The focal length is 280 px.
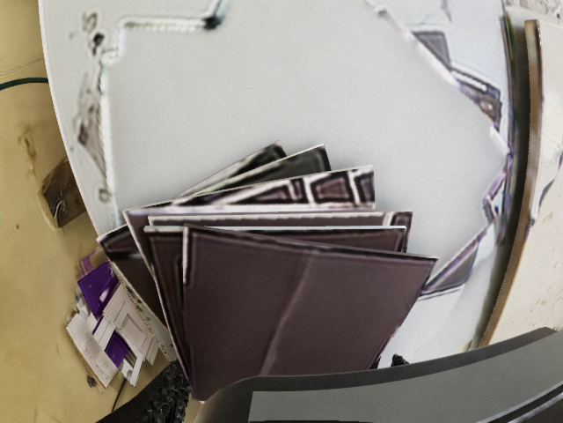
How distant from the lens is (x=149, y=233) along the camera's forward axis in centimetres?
7.6

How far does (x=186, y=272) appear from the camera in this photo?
8.0 cm

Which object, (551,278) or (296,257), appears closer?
(296,257)

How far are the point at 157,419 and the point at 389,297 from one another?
0.094 m

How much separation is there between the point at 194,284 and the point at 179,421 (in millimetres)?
72

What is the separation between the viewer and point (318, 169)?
79 mm

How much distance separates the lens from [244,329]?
91 mm

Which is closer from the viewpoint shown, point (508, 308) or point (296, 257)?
point (296, 257)

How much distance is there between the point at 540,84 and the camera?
0.201 feet

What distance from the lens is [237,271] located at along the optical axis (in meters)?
0.081

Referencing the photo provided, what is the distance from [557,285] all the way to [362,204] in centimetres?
15.1

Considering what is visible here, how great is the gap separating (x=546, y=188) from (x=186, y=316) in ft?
0.474

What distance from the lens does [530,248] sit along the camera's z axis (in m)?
0.090

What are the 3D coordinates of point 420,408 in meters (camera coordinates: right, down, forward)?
(0.008, 0.012, 0.013)

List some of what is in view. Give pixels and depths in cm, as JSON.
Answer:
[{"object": "brown panel", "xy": [258, 220], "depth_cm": 7.9}]

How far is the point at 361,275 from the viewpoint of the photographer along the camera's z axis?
85 millimetres

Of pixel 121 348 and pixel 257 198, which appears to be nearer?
pixel 257 198

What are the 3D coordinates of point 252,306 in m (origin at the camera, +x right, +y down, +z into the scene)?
(-0.009, 0.030, 0.087)
